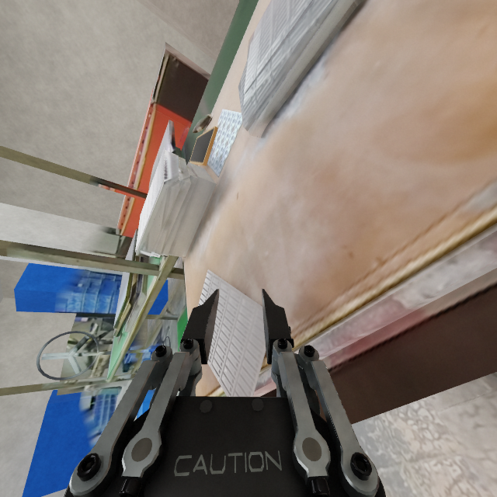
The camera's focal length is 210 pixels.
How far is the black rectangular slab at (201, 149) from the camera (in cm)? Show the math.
Actual span ≈ 9.1 cm
Endpoints: (197, 164), (208, 129)
Span in the image = √((208 − 197)² + (164 − 129)²) = 37 px
Depth = focal length × actual span / span in the image = 210 × 9.1 / 37 = 51.6 cm
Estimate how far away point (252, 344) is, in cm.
23.4
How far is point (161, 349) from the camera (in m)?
0.10
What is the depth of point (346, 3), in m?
0.21
